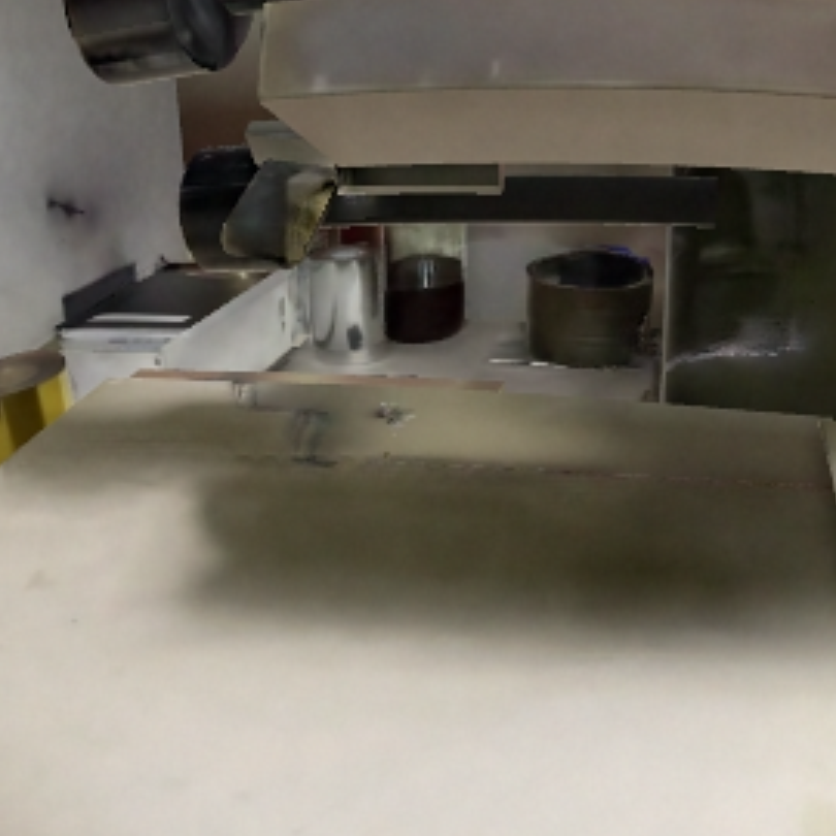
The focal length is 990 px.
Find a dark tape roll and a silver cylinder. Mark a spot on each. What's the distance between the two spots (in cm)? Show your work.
Dark tape roll: pixel (565, 329), depth ≈ 64.4 cm
Silver cylinder: pixel (345, 270), depth ≈ 66.2 cm
Difference in the image plane ≈ 15.7 cm
Depth difference = 66.2 - 64.4 = 1.8 cm
Straight-line distance = √(difference in the image plane² + depth difference²) = √(15.7² + 1.8²) = 15.8 cm
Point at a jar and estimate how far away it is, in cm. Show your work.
Position in the image: (407, 317)
Edge pixels: (383, 283), (463, 283)
Size in pixels = 463 - 383 = 80 px
Real size ≈ 5.7 cm
Distance from the camera = focal length · real size / size in pixels = 990 · 5.7 / 80 = 70.5 cm
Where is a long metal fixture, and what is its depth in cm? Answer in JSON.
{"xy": [527, 10], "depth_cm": 10.5}
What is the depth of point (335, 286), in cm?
66.8
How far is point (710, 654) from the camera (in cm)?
20.0
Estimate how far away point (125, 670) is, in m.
0.20
